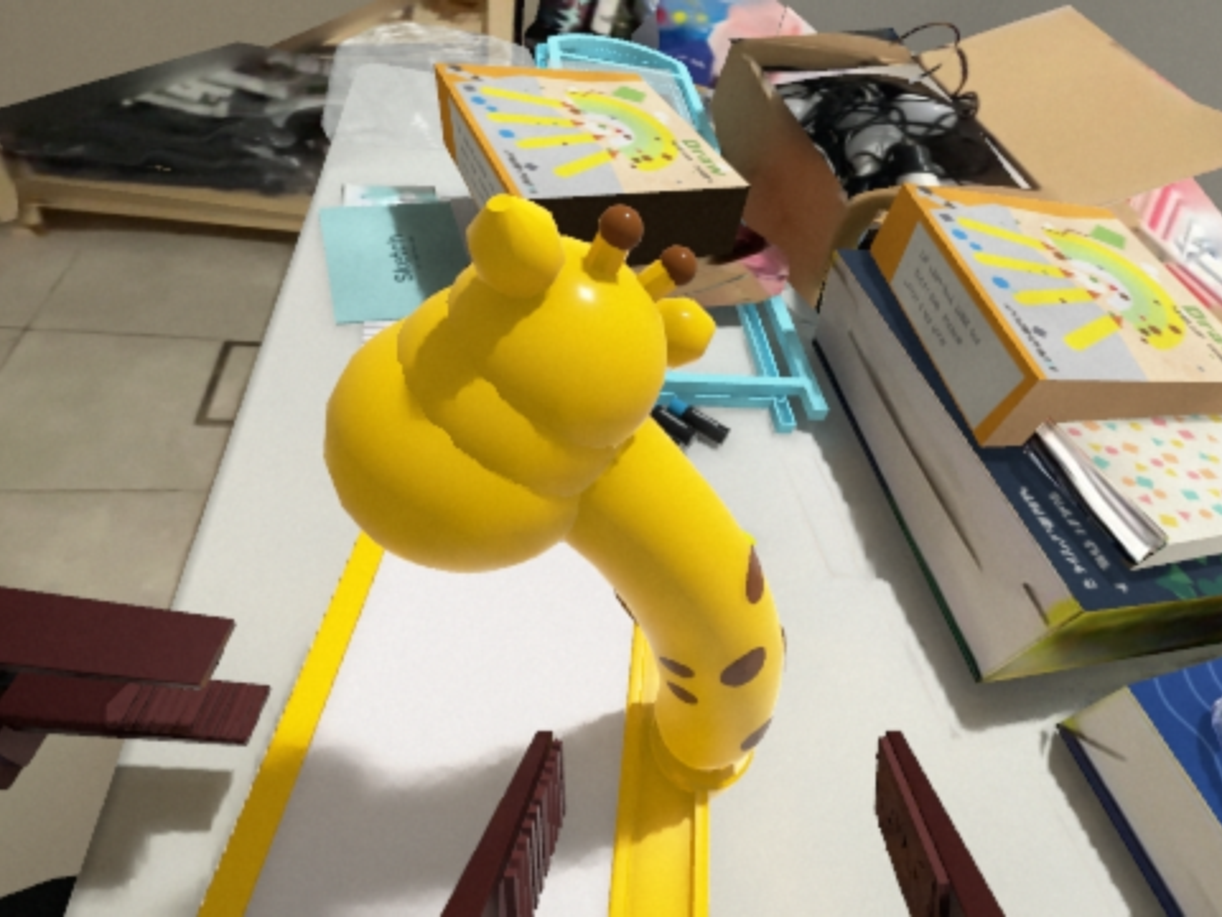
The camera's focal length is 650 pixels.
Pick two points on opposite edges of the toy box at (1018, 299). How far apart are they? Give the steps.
Physical size ≈ 22.3 cm
Edges: (904, 183), (1134, 417)
Size in pixels = √((1134 − 904)² + (417 − 183)²) = 328 px
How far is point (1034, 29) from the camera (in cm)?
68.1
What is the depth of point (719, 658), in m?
0.17
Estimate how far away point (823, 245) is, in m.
0.56
